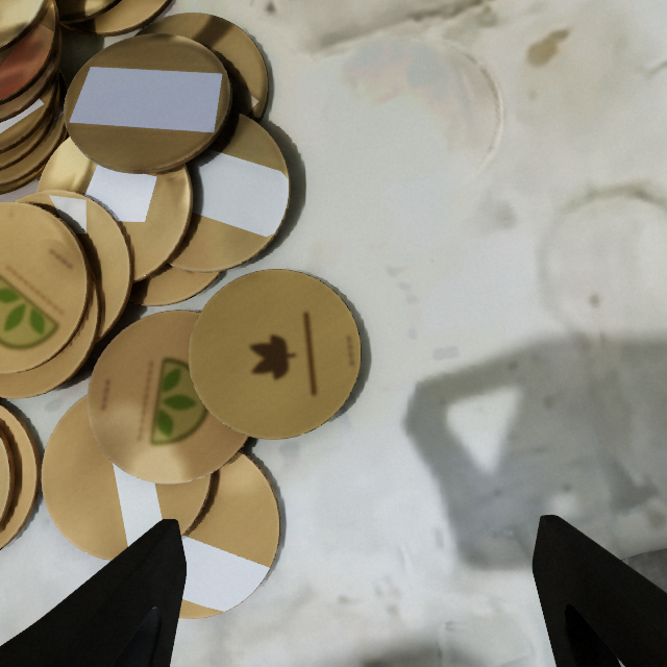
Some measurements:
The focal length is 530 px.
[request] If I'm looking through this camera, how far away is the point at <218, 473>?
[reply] 16.9cm
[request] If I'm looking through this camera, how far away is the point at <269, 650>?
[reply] 16.6cm
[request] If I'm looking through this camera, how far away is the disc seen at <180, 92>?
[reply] 17.5cm
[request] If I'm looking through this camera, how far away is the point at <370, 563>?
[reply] 16.8cm
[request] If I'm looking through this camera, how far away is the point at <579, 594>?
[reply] 8.2cm
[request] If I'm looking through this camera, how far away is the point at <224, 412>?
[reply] 16.6cm
